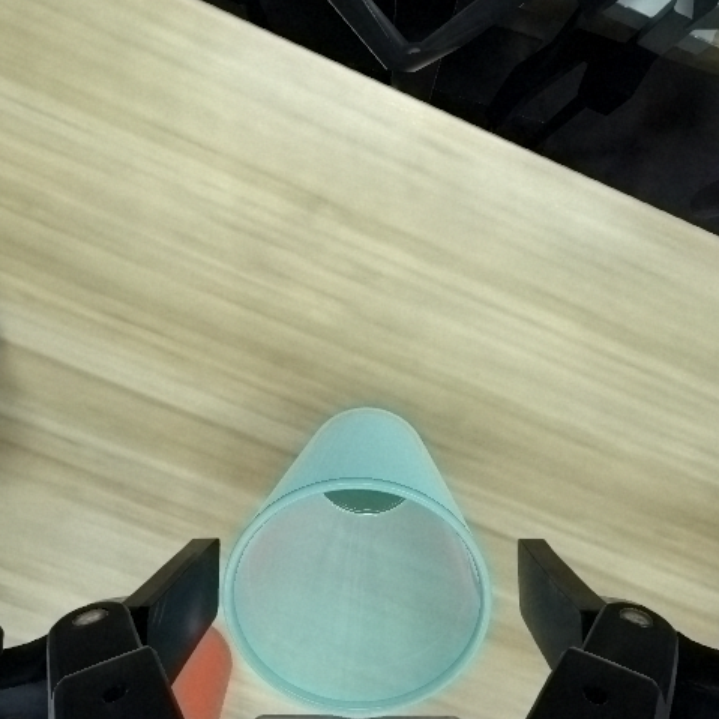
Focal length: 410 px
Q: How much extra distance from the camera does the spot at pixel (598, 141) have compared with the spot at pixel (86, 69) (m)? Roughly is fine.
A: 0.78
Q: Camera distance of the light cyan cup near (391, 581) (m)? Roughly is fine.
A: 0.16
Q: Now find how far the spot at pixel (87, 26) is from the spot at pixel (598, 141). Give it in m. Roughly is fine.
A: 1.12
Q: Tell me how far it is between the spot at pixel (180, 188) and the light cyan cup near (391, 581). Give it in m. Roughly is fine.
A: 0.18
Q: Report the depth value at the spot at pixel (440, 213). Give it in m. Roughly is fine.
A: 0.17
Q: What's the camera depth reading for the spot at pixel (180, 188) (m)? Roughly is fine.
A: 0.17
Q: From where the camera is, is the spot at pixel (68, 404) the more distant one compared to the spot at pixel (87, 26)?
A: yes
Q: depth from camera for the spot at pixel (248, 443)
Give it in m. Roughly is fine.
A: 0.20
